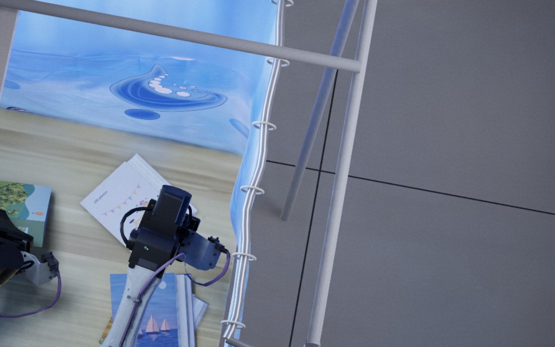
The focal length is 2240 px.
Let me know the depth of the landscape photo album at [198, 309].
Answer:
4.48 m
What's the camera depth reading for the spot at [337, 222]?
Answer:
3.17 m
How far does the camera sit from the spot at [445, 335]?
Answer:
5.27 m
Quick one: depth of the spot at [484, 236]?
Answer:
5.34 m
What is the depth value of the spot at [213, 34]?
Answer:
3.22 m
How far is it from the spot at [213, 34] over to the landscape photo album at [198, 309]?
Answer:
1.35 m
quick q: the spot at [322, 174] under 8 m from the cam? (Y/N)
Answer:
Y
